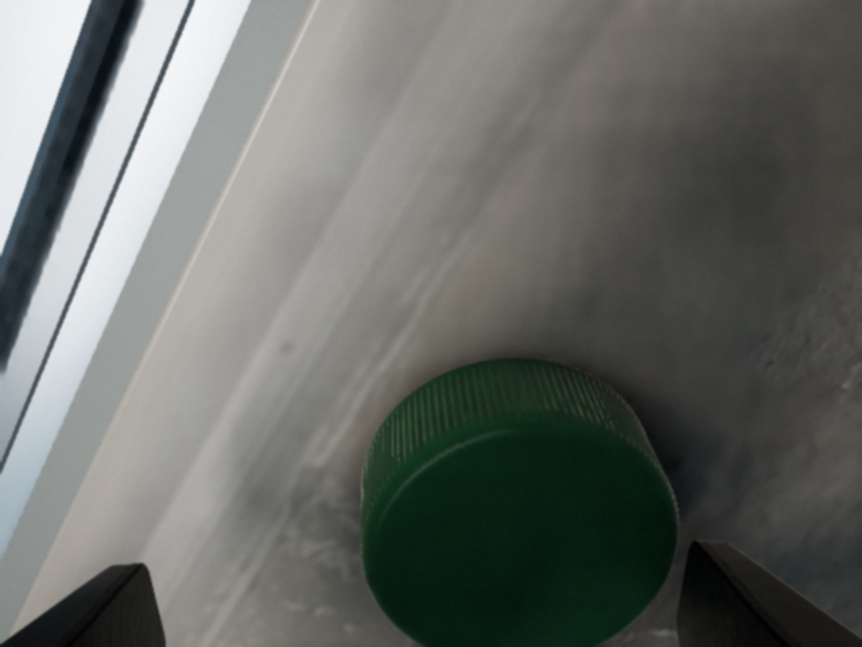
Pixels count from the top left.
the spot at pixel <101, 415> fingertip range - 2 inches
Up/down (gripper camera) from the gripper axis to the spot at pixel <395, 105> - up
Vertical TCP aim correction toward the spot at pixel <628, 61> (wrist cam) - up
